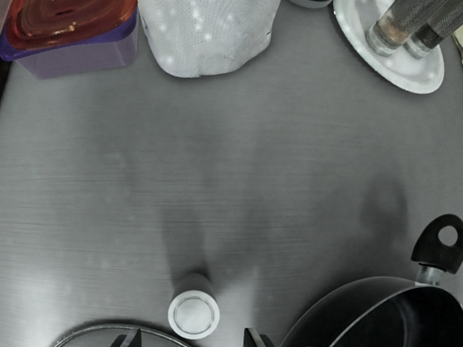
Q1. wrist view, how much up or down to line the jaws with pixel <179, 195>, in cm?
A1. Looks like 10.8 cm up.

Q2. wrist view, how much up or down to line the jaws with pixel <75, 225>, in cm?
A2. Looks like 7.4 cm up.

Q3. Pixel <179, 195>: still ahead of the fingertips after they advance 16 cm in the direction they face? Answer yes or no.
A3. no

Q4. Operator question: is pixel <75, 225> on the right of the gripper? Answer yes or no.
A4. no

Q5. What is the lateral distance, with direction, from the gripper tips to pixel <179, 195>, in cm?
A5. Something like 1.4 cm to the left.

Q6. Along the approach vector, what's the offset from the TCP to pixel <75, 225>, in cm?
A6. 11.9 cm or so.

